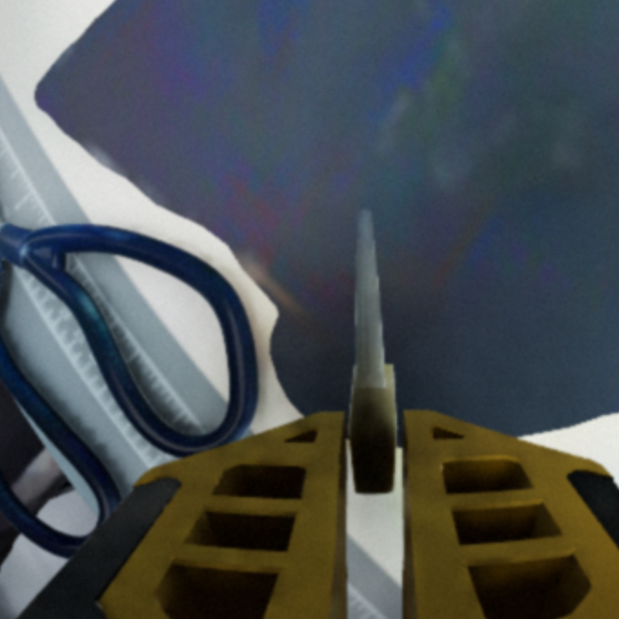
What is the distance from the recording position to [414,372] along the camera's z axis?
0.161m

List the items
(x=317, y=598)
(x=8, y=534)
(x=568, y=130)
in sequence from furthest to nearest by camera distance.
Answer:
(x=8, y=534) → (x=568, y=130) → (x=317, y=598)

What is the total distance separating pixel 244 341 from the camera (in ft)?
0.544

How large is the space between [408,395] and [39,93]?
0.179 metres

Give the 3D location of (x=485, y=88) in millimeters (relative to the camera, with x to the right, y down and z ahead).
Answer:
(56, -69, 160)

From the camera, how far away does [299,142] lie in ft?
0.555

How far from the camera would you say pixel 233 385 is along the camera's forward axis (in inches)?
6.53

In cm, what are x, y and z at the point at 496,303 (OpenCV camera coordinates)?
(5.5, -0.1, 15.9)

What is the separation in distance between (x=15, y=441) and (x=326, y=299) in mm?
448

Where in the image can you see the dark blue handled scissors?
[233, 321]

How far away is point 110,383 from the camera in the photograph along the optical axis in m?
0.168

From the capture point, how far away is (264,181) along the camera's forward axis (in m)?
0.174

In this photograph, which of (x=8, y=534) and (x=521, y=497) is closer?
(x=521, y=497)

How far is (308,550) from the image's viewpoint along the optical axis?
0.053 m

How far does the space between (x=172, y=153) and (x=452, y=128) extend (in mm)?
93

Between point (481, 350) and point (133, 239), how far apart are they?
0.113 m

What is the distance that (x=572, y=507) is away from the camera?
5.5cm

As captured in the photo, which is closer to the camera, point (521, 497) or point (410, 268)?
point (521, 497)
